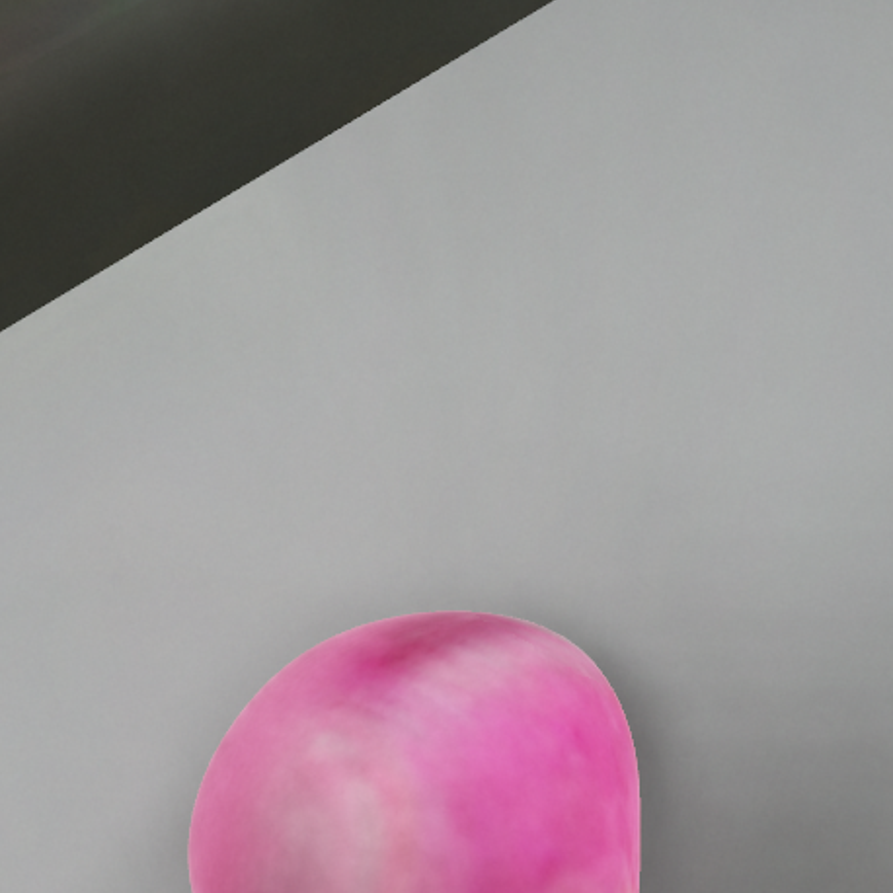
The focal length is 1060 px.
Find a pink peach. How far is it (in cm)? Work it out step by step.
Position in the image: (472, 802)
Edge pixels: (189, 863), (639, 863)
Size in pixels = 639 - 189 = 450 px
Physical size ≈ 6.5 cm
Distance from the camera = focal length * physical size / size in pixels = 1060 * 6.5 / 450 = 15.3 cm
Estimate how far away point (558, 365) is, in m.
0.234
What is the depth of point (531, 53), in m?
0.255
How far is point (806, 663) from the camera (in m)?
0.217
